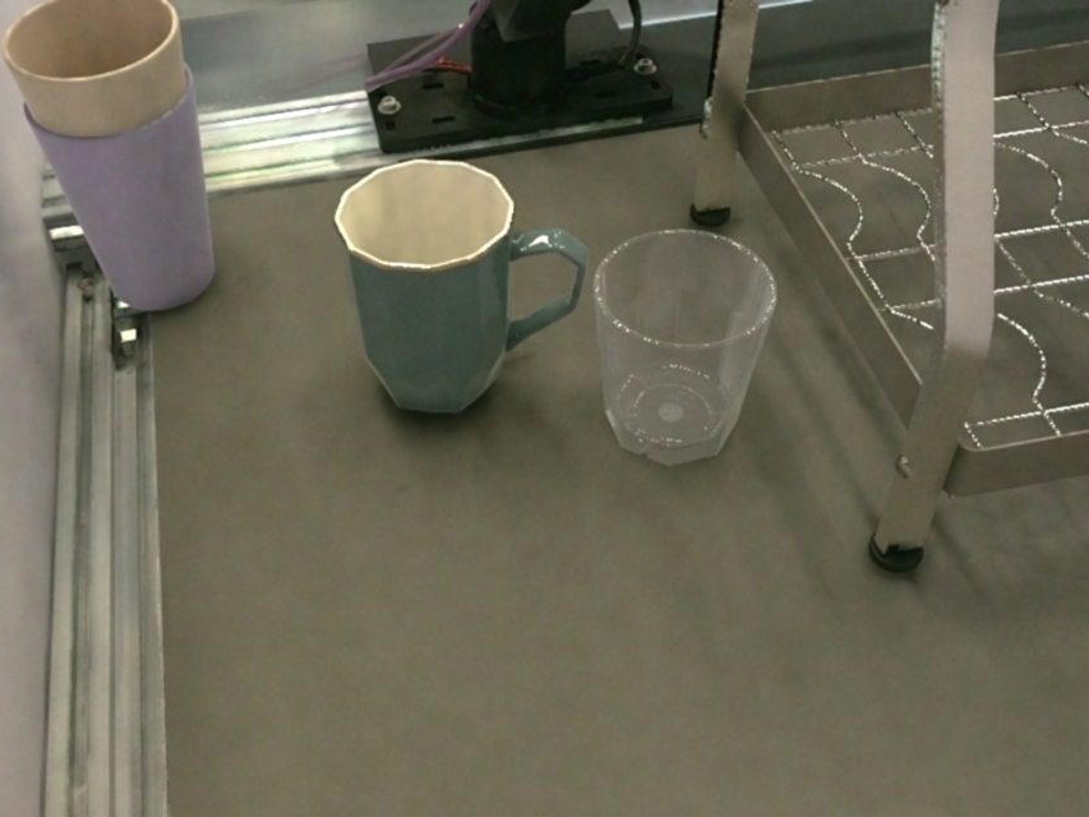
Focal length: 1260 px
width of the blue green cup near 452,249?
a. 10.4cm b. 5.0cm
a

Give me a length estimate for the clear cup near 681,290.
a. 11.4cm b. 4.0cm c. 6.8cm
a

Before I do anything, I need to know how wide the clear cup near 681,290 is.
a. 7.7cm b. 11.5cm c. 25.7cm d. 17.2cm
a

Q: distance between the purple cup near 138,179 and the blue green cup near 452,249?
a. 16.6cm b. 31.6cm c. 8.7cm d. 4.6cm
a

